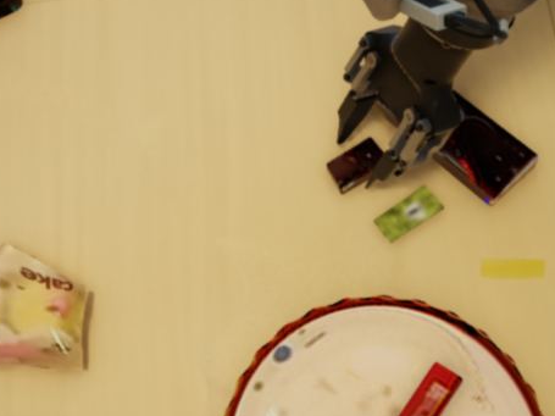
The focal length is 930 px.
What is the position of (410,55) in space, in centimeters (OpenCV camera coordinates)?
(8.9, -10.2, 61.6)

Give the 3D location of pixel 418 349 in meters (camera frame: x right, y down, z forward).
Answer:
(0.104, 0.104, 0.686)

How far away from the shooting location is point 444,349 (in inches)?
26.77

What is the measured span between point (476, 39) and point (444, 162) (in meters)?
0.183

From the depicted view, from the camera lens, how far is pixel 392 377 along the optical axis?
0.688 meters

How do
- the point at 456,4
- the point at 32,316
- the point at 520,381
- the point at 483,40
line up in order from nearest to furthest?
the point at 456,4 → the point at 483,40 → the point at 520,381 → the point at 32,316

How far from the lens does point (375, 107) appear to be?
0.774 meters

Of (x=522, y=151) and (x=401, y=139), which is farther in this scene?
(x=522, y=151)

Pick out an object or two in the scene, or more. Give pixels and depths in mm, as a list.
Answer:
- dark red block (447, 386): 665 mm
- wrapped snack (35, 334): 700 mm
- flat green block (386, 222): 740 mm
- small dark box (364, 154): 752 mm

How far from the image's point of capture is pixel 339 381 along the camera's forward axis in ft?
2.266

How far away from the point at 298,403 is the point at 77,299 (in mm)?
188

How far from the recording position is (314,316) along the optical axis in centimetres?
67.9

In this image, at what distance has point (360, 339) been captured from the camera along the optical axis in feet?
2.271

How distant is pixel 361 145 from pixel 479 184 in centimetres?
10.0

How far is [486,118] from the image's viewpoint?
0.744 meters

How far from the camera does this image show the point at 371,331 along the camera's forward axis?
2.262ft

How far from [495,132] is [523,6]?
196 mm

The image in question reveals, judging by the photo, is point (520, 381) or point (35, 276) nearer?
point (520, 381)
